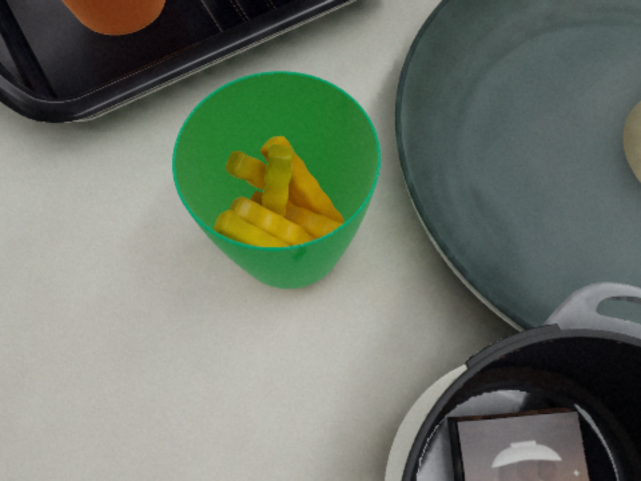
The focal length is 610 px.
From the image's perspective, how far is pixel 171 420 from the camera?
0.878ft

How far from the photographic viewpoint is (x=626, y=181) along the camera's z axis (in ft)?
0.993

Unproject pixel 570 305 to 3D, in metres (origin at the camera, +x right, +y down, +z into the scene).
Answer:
(0.079, 0.020, 0.190)

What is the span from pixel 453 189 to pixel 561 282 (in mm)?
68

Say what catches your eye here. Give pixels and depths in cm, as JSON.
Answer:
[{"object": "toy fry", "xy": [245, 163], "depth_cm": 26.6}]

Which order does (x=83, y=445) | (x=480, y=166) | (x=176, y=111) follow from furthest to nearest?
(x=176, y=111) > (x=480, y=166) > (x=83, y=445)

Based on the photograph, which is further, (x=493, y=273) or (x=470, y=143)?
(x=470, y=143)

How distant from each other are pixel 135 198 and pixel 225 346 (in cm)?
9.1

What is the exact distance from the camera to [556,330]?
0.182 m

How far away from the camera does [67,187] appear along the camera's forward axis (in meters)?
0.315

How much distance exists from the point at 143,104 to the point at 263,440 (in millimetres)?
189

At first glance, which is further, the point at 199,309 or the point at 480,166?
the point at 480,166

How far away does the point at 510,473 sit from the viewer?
0.225 m

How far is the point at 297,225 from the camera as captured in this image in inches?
10.86

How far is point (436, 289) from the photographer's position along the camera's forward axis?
28.9 centimetres

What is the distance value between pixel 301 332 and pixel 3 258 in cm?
14.9

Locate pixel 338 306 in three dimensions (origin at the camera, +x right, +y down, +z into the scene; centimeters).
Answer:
(0.9, 3.1, 28.7)

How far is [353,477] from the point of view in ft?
0.841
